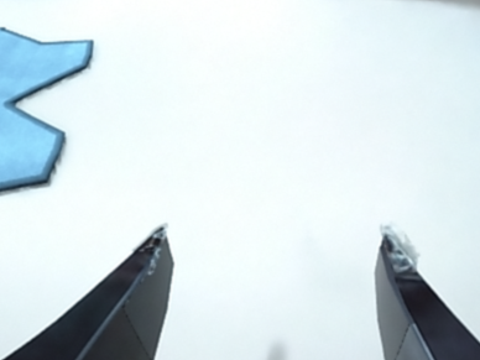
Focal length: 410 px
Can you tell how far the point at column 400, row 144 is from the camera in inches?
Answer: 13.6 in
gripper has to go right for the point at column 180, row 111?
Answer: no
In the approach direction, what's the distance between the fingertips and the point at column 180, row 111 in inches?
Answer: 9.1 in
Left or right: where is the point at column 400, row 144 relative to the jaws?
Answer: right
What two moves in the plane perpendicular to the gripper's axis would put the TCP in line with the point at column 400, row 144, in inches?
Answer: 3.6 in to the right, 4.1 in down
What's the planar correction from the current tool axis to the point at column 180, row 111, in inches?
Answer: 4.1 in to the left, 3.2 in down
